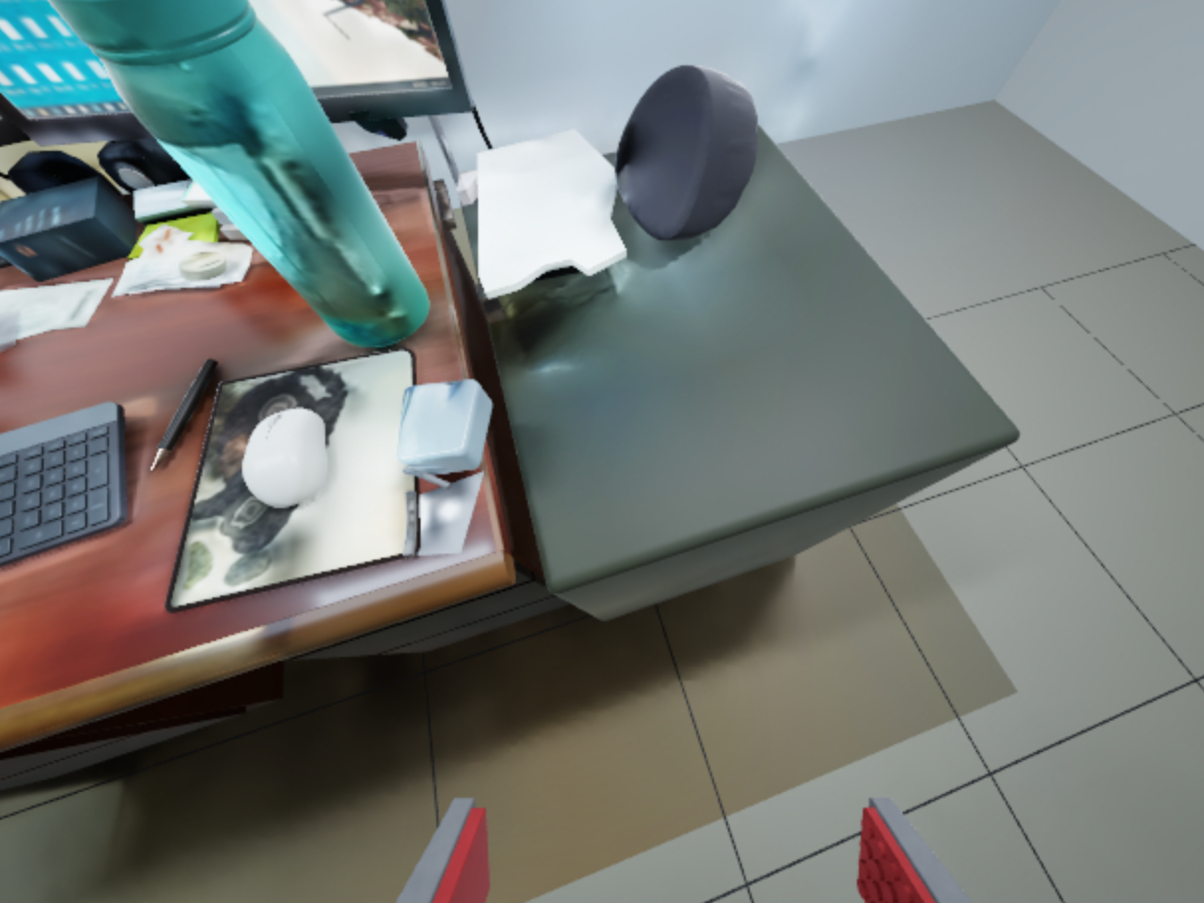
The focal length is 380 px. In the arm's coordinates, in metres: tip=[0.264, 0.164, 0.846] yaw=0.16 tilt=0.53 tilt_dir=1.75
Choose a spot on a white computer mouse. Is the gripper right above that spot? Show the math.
White computer mouse: at (296, 441)
Where the gripper would land: (637, 654)
Offset right in the image ≈ -0.318 m
Offset up in the image ≈ 0.201 m
Image right, in the arm's axes = (cos(yaw), sin(yaw)) = (cos(0.16), sin(0.16)) = (0.987, 0.159)
Image up, in the arm's axes = (-sin(yaw), cos(yaw)) = (-0.159, 0.987)
Move = offset right × image right + offset up × image up = -0.318 × (0.987, 0.159) + 0.201 × (-0.159, 0.987) = (-0.346, 0.148) m
New position = tip + move = (0.264, 0.164) + (-0.346, 0.148) = (-0.082, 0.312) m
Length of the move = √((-0.346)² + 0.148²) = 0.376 m
Lined up (within 0.02 m)? 0.376 ≥ 0.02, so no
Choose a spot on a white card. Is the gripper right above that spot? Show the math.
White card: at (455, 505)
Where the gripper would land: (637, 654)
Offset right in the image ≈ -0.174 m
Offset up in the image ≈ 0.150 m
Image right, in the arm's axes = (cos(yaw), sin(yaw)) = (cos(0.16), sin(0.16)) = (0.987, 0.159)
Image up, in the arm's axes = (-sin(yaw), cos(yaw)) = (-0.159, 0.987)
Move = offset right × image right + offset up × image up = -0.174 × (0.987, 0.159) + 0.150 × (-0.159, 0.987) = (-0.196, 0.120) m
New position = tip + move = (0.264, 0.164) + (-0.196, 0.120) = (0.068, 0.284) m
Length of the move = √((-0.196)² + 0.120²) = 0.230 m
Lined up (within 0.02 m)? 0.230 ≥ 0.02, so no
